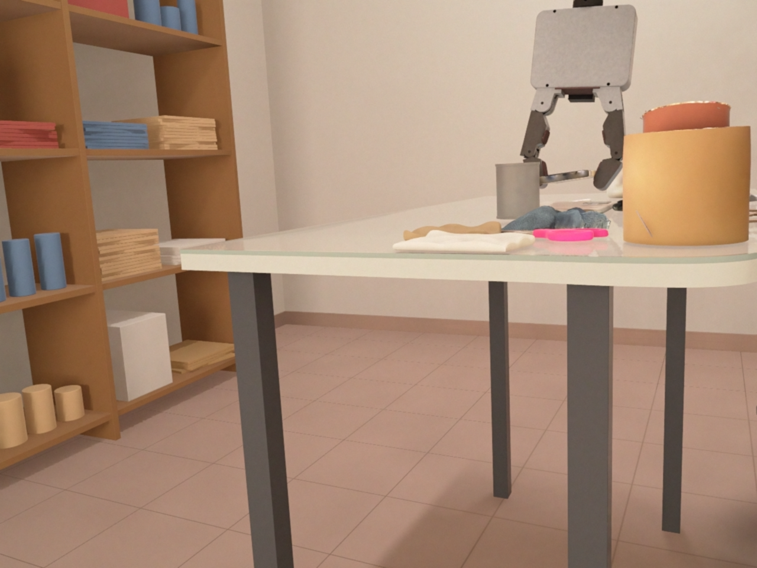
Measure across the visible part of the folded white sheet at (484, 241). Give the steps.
Physical size ≈ 12.5 cm
Opposite edges: (409, 240), (534, 243)
Size in pixels = √((534 - 409)² + (243 - 240)²) = 125 px
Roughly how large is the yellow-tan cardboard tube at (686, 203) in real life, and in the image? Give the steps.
Physical size ≈ 10.4 cm
Opposite edges: (686, 129), (686, 246)
Size in pixels = 246 - 129 = 117 px
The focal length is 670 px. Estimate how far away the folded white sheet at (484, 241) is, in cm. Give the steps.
Depth = focal length · physical size / size in pixels = 670 · 12.5 / 125 = 67.0 cm
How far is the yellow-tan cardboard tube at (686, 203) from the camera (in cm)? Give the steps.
Depth = focal length · physical size / size in pixels = 670 · 10.4 / 117 = 59.6 cm
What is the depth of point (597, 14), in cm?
106.0
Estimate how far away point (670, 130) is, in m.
0.620
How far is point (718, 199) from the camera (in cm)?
59.8
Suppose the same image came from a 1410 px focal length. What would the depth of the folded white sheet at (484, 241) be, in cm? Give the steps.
Depth = focal length · physical size / size in pixels = 1410 · 12.5 / 125 = 141.0 cm
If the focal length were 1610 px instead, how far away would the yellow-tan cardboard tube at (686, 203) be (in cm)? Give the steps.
Depth = focal length · physical size / size in pixels = 1610 · 10.4 / 117 = 143.1 cm
